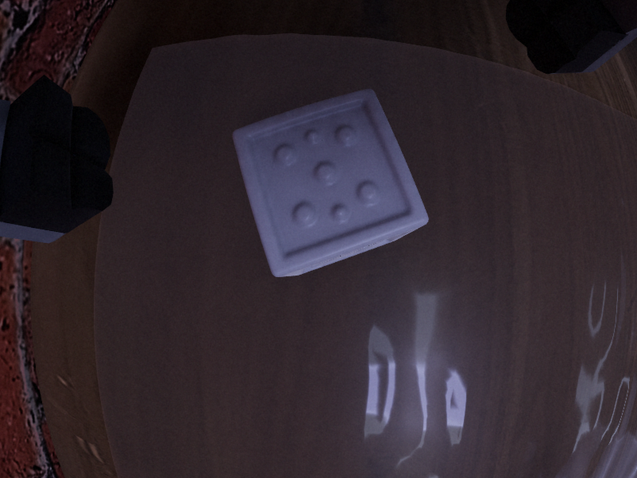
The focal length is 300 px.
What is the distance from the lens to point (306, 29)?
161 mm

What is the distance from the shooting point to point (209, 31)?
165 millimetres

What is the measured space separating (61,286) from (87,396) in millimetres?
75

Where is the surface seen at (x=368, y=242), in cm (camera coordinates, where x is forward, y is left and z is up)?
(8.9, -1.5, -0.1)

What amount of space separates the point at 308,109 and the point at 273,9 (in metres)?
0.138

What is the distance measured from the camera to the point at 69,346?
146 mm

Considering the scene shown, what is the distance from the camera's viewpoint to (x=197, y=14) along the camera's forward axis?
169mm

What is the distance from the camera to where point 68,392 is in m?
0.143

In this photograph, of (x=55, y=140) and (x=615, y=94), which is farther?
(x=615, y=94)

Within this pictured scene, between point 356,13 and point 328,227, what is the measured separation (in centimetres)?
16.5

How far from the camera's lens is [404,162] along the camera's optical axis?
0.091 meters

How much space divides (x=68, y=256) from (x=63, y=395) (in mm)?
102

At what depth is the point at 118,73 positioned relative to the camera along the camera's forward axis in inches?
6.55

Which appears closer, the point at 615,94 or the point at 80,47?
the point at 615,94

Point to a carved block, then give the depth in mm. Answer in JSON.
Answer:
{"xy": [325, 205], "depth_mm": 93}

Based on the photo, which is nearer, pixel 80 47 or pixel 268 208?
pixel 268 208

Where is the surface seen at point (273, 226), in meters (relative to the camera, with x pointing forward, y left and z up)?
(0.092, 0.014, 0.004)

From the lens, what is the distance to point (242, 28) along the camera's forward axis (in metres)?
0.164
